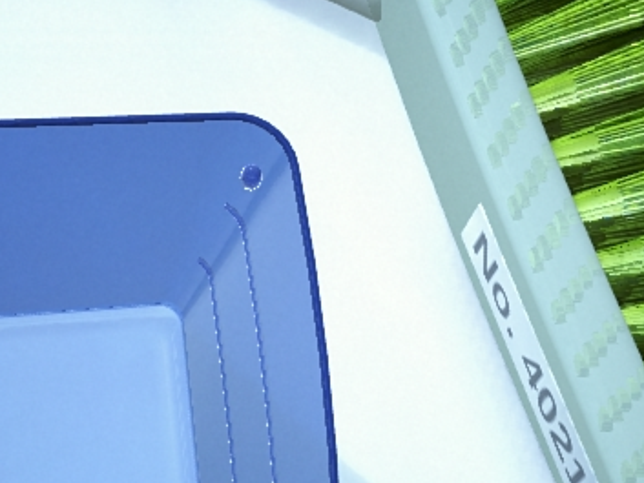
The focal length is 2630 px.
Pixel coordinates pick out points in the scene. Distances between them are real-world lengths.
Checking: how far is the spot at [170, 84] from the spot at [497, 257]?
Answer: Around 5.9 centimeters
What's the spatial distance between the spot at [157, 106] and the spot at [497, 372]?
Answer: Around 6.4 centimeters
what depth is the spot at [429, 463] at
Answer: Around 37.7 centimeters
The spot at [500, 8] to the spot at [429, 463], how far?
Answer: Around 6.6 centimeters
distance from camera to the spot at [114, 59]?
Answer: Around 39.1 centimeters
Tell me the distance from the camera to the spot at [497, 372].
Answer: Around 38.2 centimeters
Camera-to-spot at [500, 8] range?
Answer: Around 37.5 centimeters
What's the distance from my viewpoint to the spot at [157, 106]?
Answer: Around 39.0 centimeters
